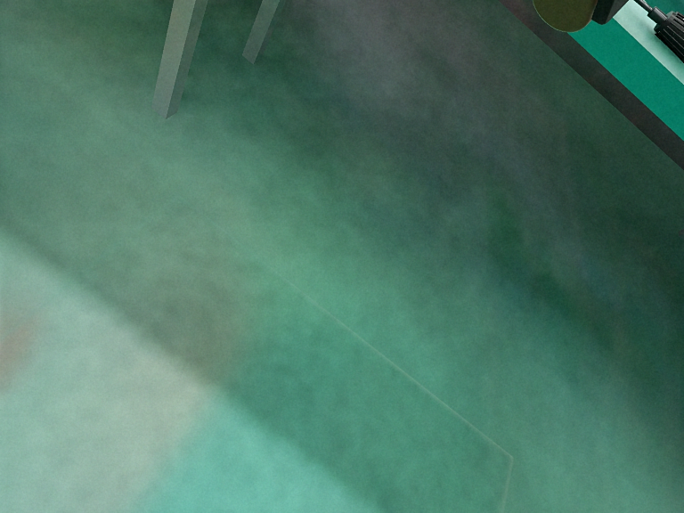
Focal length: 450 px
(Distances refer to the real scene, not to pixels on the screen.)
Distance from the spot at (669, 6) to the spot at (597, 19)? -> about 42.0 cm
Could you estimate how far the spot at (175, 12) is from the camera? -> about 81.9 cm
Say how far the spot at (273, 2) is from the spot at (574, 9). -> about 117.9 cm
Say the depth of the spot at (597, 19). -> about 9.9 cm
For this image, determine the depth of the spot at (273, 2). -> about 110.6 cm
